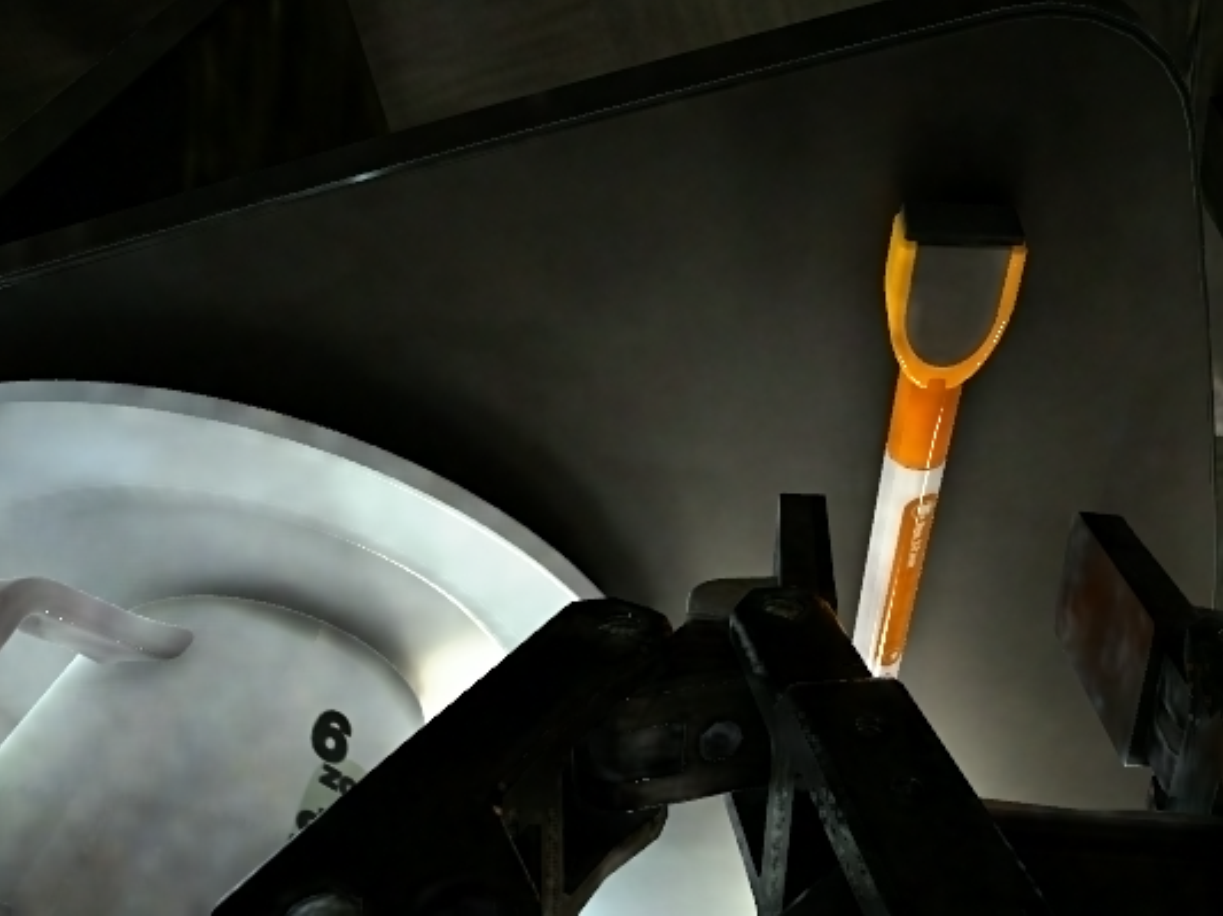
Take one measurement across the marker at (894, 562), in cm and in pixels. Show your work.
Physical size ≈ 1.0 cm
Opposite edges: (867, 557), (922, 567)
Size in pixels = √((922 − 867)² + (567 − 557)²) = 56 px
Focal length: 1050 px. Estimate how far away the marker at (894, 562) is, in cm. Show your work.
Depth = focal length × physical size / size in pixels = 1050 × 1.0 / 56 = 18.8 cm
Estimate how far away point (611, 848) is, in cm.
11.6
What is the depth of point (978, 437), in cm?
18.6
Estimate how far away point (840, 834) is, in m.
0.084
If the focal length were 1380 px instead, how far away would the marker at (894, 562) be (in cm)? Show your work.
Depth = focal length × physical size / size in pixels = 1380 × 1.0 / 56 = 24.6 cm
